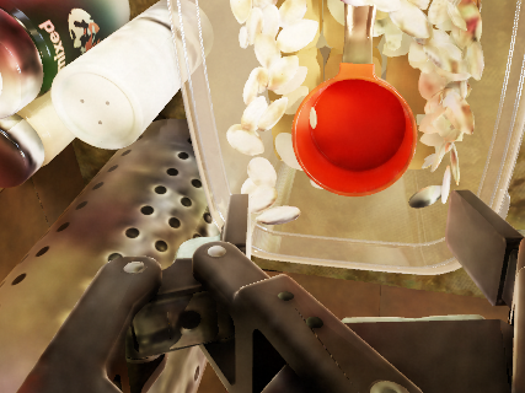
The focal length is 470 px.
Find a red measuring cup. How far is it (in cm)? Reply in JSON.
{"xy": [351, 130], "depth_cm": 23.2}
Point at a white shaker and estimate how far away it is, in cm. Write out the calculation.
Position in the image: (97, 98)
Edge pixels: (100, 41), (154, 118)
Span in pixels = √((154 − 100)² + (118 − 41)²) = 94 px
Physical span ≈ 3.7 cm
Distance = focal length × physical span / span in pixels = 470 × 3.7 / 94 = 18.5 cm
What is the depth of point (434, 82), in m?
0.208
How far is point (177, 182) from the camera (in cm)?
23.5
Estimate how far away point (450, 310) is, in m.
0.307
